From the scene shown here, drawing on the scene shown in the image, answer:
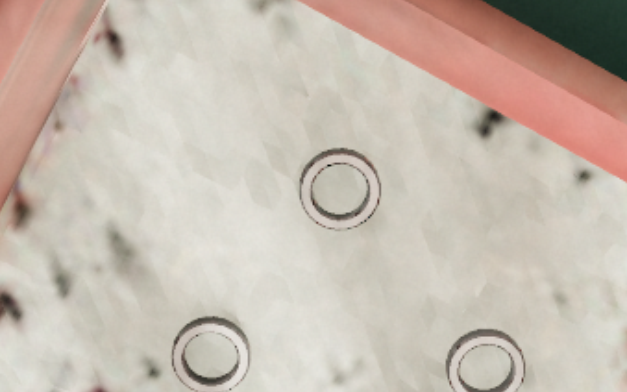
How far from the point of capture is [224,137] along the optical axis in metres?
0.204

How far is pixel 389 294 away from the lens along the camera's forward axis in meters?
0.211

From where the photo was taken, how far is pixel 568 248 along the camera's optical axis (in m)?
0.209

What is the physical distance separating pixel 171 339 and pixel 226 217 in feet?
0.066

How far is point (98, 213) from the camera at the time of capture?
0.676 feet

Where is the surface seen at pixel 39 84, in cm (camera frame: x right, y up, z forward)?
(-3.1, 1.2, 16.7)

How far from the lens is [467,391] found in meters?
0.211

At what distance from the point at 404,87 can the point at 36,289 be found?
0.192 ft

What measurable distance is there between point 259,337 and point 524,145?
4.6 centimetres

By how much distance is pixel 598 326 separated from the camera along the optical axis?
0.213m

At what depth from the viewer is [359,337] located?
0.212 m

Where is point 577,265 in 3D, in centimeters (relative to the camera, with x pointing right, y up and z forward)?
(3.7, -1.0, 21.0)

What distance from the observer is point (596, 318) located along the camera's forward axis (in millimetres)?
213

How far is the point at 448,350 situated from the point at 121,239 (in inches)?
1.93

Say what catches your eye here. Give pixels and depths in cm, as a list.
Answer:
- ring (516, 376): 21.1 cm
